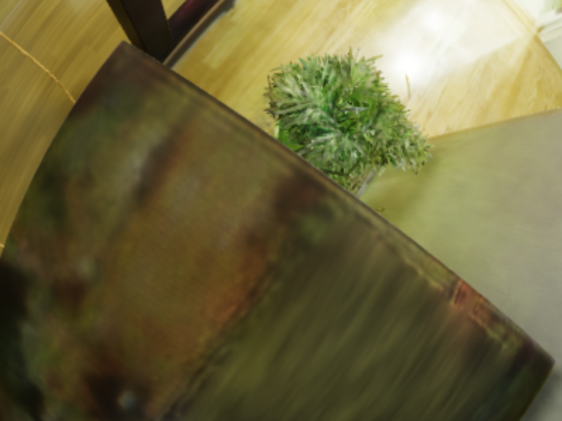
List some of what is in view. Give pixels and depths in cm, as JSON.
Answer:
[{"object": "small bushy plant", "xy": [352, 96], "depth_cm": 53.3}]

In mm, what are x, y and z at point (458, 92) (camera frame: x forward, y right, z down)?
(970, 629, -434)

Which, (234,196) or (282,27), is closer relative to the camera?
(234,196)

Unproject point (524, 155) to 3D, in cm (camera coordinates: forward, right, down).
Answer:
(32.6, 31.5, -7.5)

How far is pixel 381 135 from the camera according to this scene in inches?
19.84

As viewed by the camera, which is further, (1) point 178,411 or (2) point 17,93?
(2) point 17,93

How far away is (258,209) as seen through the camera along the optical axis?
121mm

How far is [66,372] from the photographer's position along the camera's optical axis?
109 millimetres

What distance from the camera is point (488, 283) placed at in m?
0.284

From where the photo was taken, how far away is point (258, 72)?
0.857 m

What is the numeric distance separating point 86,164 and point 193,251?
55 millimetres

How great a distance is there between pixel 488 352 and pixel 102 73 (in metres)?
0.241

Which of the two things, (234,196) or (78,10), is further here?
(78,10)

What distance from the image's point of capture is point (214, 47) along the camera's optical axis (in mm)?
832

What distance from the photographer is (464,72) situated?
97.2 centimetres

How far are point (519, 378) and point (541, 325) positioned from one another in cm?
7.6

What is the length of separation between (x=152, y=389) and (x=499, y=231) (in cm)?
36.8

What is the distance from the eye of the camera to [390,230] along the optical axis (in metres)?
0.130
